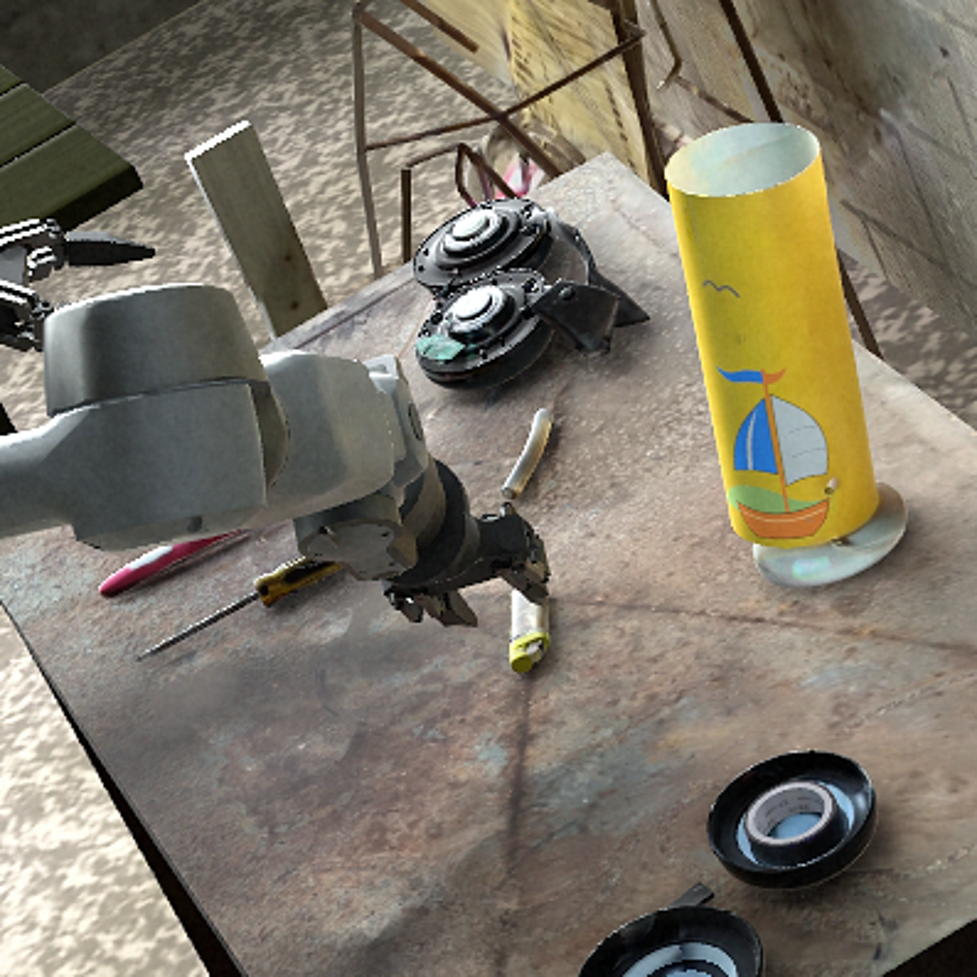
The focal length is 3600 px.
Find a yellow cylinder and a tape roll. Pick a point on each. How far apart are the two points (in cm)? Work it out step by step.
Yellow cylinder: at (776, 419), depth ≈ 215.2 cm
Tape roll: at (783, 803), depth ≈ 202.6 cm
Offset across the image ≈ 21.9 cm
Depth offset = 215.2 − 202.6 = 12.6 cm
Distance = √(offset across the image² + depth offset²) = √(21.9² + 12.6²) = 25.3 cm
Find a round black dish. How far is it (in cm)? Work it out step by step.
Position in the image: (722, 840)
Opposite edges: (714, 853), (873, 789)
Size in pixels = √((873 − 714)² + (853 − 789)²) = 171 px
Actual size ≈ 9.6 cm
Depth = focal length × actual size ÷ size in pixels = 3600 × 9.6 ÷ 171 = 202.1 cm
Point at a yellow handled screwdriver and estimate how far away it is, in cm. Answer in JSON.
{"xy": [294, 579], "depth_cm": 242.5}
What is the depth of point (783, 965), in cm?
194.1
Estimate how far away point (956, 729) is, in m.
2.048
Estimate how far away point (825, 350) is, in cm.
213.9
